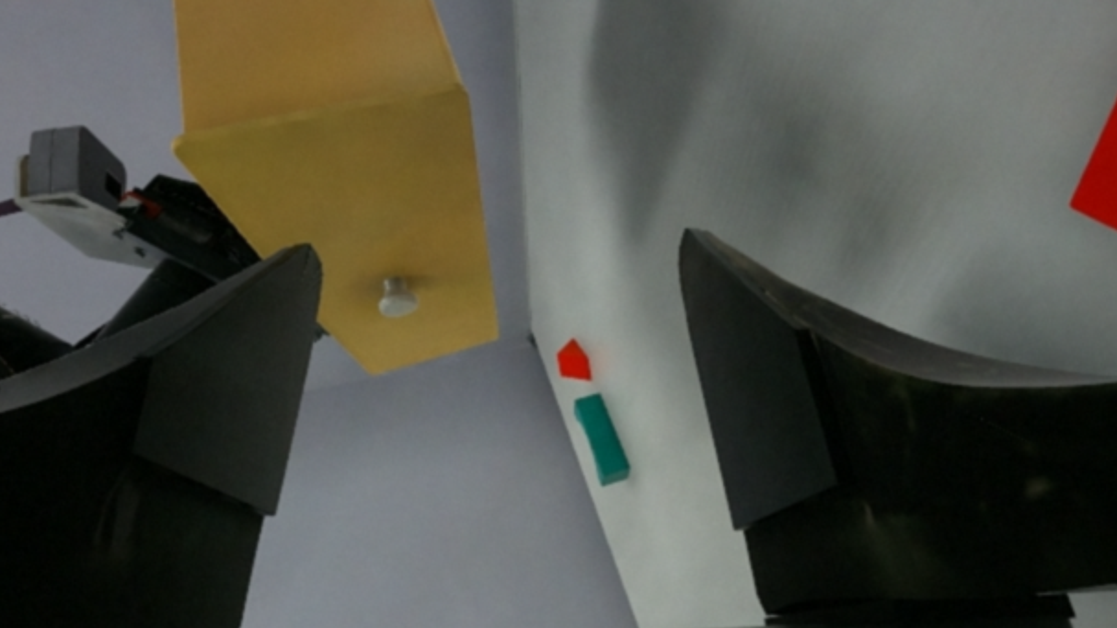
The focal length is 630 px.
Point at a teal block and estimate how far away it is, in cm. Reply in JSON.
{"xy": [608, 472], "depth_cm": 53.1}
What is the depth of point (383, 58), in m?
0.156
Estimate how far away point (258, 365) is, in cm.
11.8
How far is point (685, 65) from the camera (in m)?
0.273
